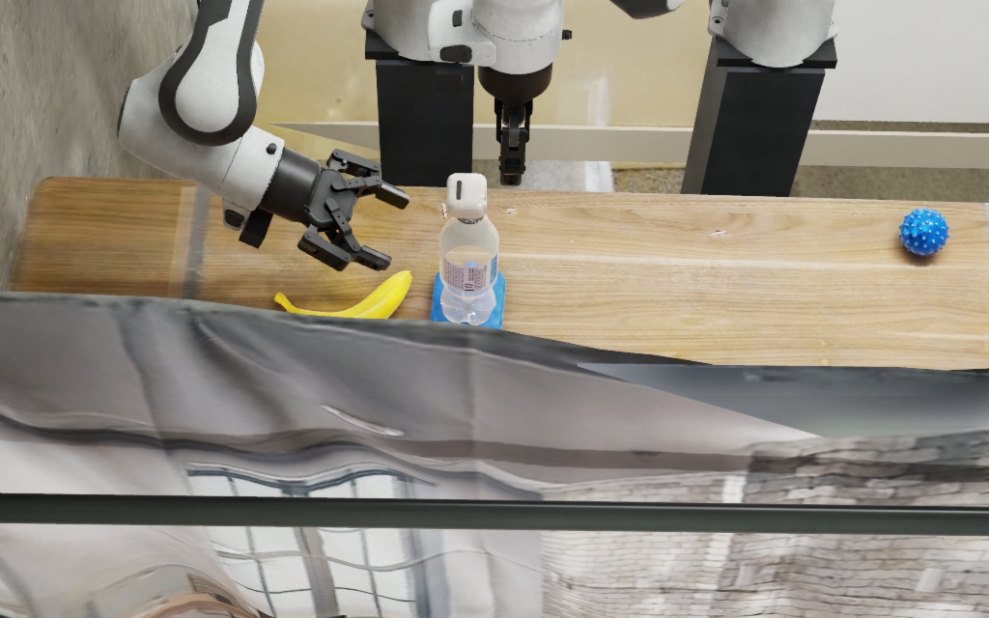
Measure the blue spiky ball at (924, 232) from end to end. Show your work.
Real size: about 6.1 cm
Edges: (924, 208), (924, 255)
Apparent size = 255 - 208 = 47 px
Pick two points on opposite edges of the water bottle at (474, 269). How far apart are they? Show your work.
Real size: about 6.8 cm
Edges: (439, 269), (497, 269)
Apparent size = 497 - 439 = 58 px
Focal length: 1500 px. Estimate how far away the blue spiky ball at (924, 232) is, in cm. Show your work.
Distance from the camera = focal length * real size / apparent size = 1500 * 6.1 / 47 = 194.7 cm
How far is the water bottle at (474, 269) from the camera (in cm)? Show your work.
Distance from the camera = focal length * real size / apparent size = 1500 * 6.8 / 58 = 175.9 cm
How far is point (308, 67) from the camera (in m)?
2.982
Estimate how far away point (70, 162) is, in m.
2.143
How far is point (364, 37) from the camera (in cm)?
293.7
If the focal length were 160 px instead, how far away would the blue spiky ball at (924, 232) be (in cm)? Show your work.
Distance from the camera = focal length * real size / apparent size = 160 * 6.1 / 47 = 20.8 cm
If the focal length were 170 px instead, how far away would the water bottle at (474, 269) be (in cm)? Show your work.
Distance from the camera = focal length * real size / apparent size = 170 * 6.8 / 58 = 19.9 cm
